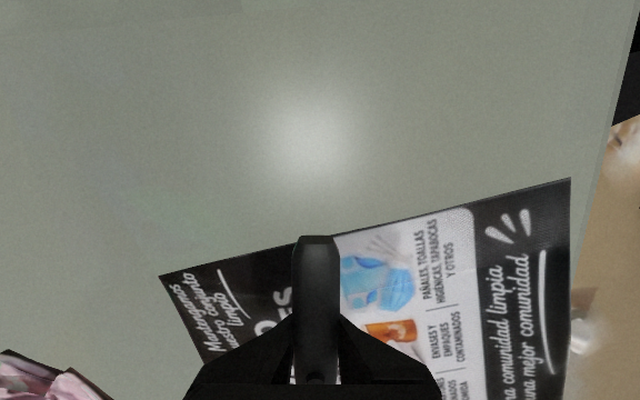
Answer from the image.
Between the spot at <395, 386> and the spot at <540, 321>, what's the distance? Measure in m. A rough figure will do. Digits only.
0.20

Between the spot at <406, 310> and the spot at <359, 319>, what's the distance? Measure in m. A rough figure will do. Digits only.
0.04

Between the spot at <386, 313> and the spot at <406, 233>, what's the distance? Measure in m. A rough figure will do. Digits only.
0.07

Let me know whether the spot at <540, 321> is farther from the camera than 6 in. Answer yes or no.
Yes

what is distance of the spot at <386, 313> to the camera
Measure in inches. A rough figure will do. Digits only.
7

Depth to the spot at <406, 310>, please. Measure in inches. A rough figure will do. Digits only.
7

